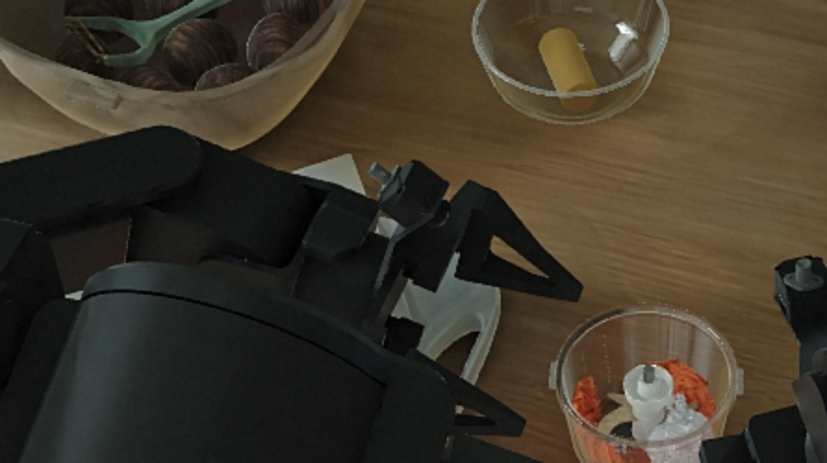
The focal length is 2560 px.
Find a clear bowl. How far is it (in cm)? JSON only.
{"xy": [627, 26], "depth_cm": 165.4}
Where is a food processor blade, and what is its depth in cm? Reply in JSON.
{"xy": [635, 404], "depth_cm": 141.6}
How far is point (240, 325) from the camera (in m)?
0.837
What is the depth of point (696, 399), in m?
1.444
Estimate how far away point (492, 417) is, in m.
1.396
